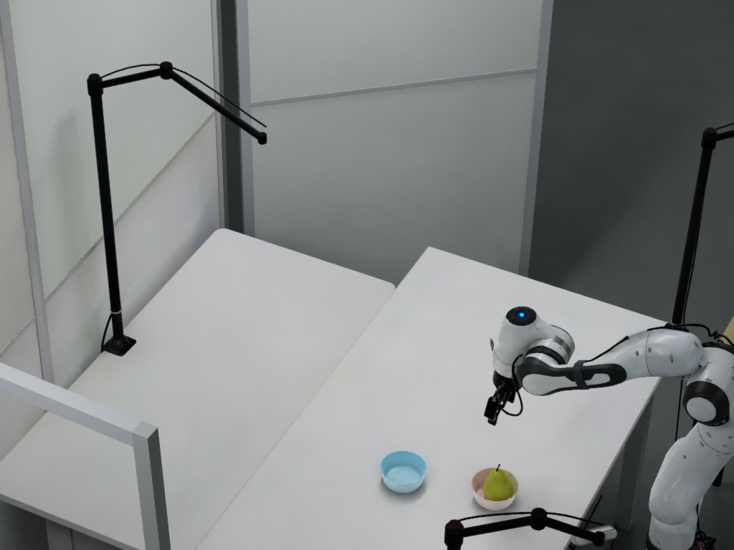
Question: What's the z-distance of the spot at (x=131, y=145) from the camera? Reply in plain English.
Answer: It's about 4.87m away.

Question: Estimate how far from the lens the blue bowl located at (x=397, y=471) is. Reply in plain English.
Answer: It's about 4.62m away.

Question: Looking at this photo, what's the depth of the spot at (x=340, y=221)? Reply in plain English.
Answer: About 5.73m from the camera.

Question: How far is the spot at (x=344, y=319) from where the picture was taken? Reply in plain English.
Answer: About 5.08m.

